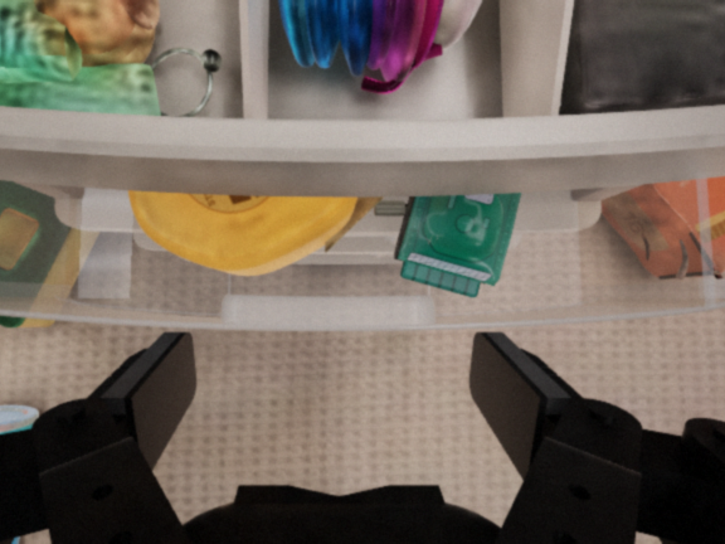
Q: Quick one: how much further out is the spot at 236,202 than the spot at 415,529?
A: 5.6 centimeters.
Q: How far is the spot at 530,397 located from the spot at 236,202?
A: 8.9 centimeters.
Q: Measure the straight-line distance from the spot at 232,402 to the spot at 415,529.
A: 24.2 centimeters.
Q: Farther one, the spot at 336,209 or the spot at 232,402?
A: The spot at 232,402.
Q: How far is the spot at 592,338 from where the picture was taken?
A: 29.3 centimeters.
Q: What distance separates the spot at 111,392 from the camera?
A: 7.9 centimeters.
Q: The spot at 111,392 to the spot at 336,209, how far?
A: 7.2 centimeters.
